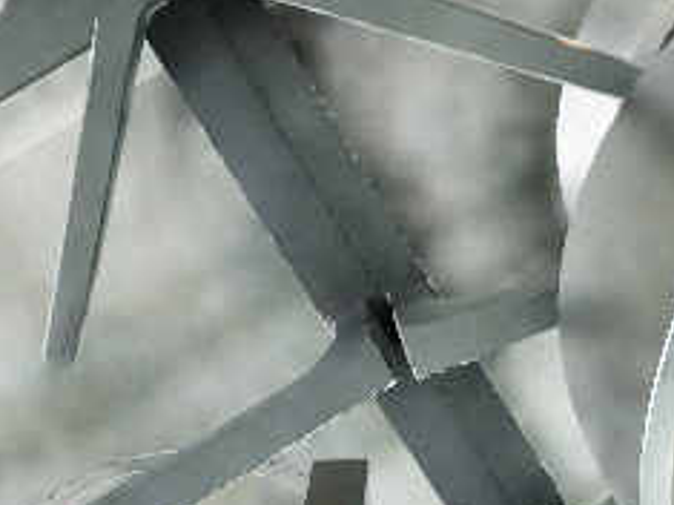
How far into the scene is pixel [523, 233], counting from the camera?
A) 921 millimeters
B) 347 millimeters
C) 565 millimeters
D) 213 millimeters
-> B
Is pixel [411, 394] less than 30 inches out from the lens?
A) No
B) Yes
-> B
